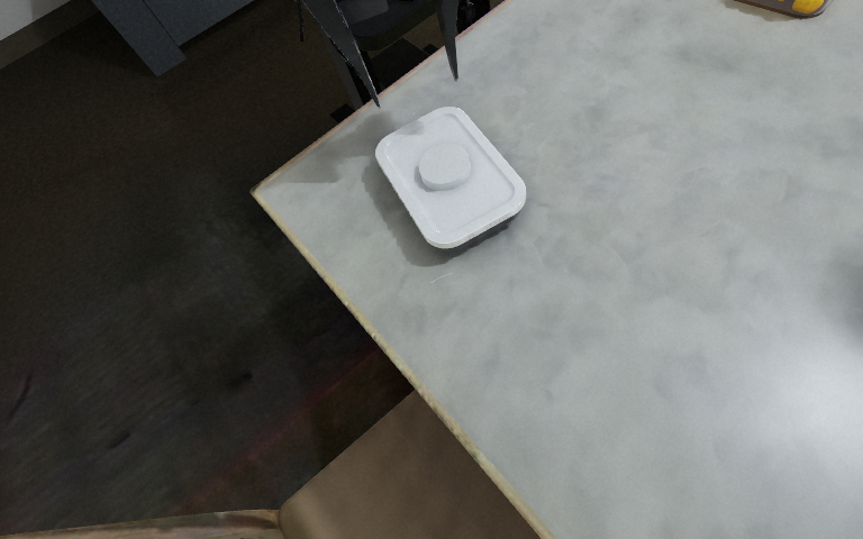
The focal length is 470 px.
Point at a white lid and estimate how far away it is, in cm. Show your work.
Location: (436, 173)
Edge pixels: (404, 206), (495, 149)
Size in pixels = √((495 - 404)² + (206 - 149)²) = 107 px
Real size ≈ 10.6 cm
Depth = focal length · real size / size in pixels = 470 · 10.6 / 107 = 46.6 cm
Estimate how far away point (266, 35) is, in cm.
207.6
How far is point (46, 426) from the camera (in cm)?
134.9
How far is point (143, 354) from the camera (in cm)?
139.9
